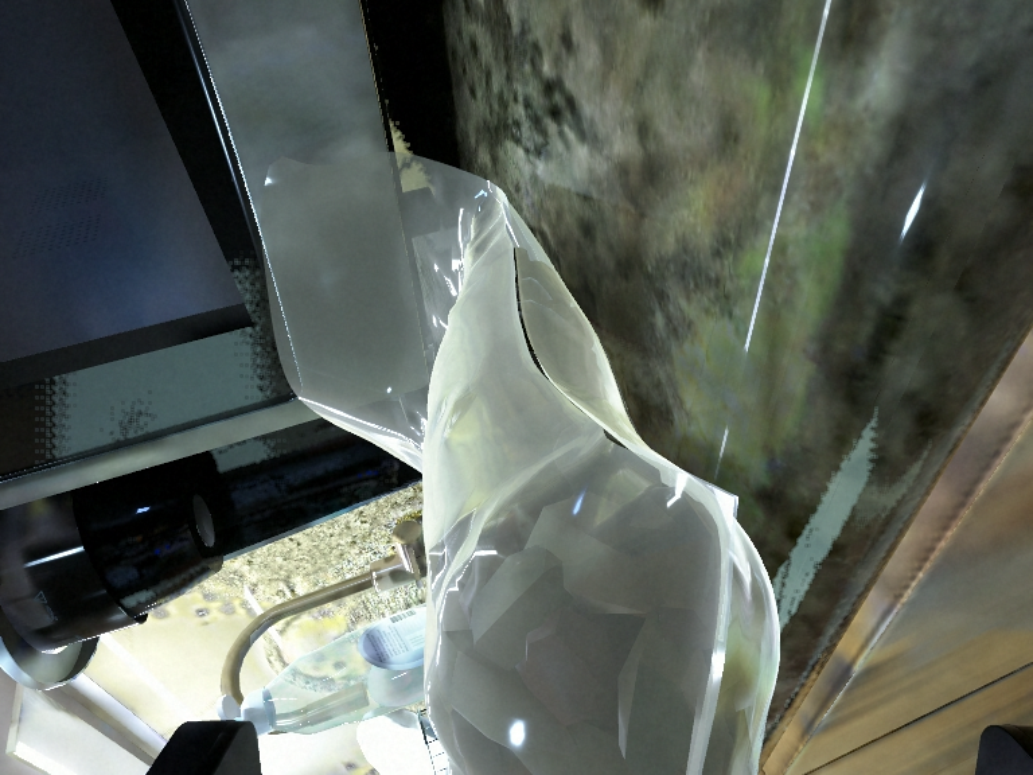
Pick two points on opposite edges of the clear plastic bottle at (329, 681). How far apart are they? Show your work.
True size ~ 6.9 cm
Opposite edges: (317, 648), (346, 723)
Apparent size = sqrt((346 - 317)**2 + (723 - 648)**2) = 80 px
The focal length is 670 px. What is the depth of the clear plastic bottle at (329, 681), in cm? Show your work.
Depth = focal length * true size / apparent size = 670 * 6.9 / 80 = 57.8 cm
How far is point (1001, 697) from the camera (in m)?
0.55
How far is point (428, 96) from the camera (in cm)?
27.4
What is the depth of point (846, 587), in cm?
12.6
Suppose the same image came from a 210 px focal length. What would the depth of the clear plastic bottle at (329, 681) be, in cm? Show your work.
Depth = focal length * true size / apparent size = 210 * 6.9 / 80 = 18.1 cm
